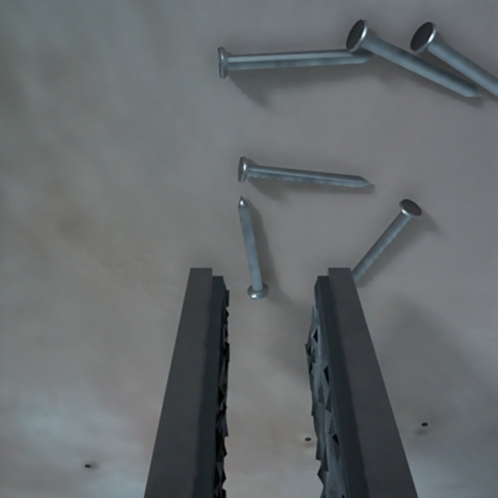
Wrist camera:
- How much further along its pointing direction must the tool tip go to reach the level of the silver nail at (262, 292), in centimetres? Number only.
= 0.7
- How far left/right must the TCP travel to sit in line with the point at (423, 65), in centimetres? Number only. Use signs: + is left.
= -2.2
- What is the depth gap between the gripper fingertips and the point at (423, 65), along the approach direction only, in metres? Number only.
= 0.008
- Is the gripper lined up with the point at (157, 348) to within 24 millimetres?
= No
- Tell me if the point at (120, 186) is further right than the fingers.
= No
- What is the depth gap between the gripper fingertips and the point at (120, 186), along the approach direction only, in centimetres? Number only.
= 1.0
